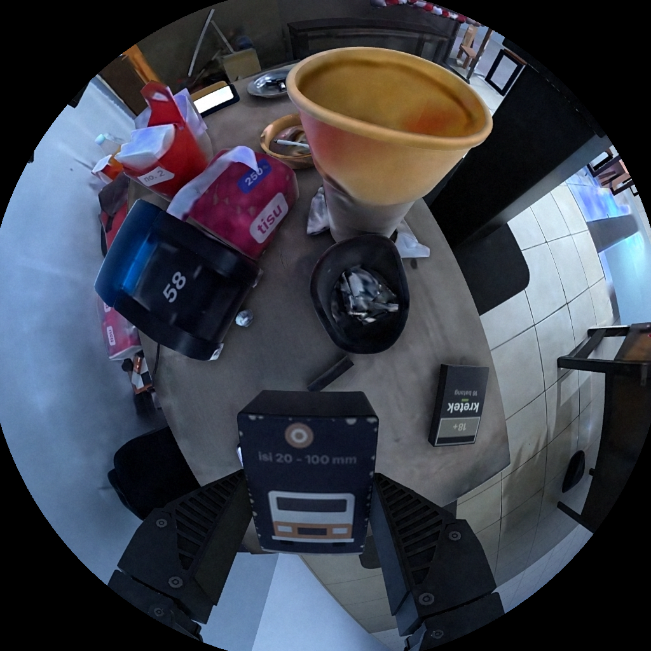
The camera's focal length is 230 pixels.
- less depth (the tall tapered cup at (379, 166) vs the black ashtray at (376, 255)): the tall tapered cup
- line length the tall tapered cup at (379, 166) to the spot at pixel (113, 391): 70.9 cm
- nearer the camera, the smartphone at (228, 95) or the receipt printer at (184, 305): the receipt printer
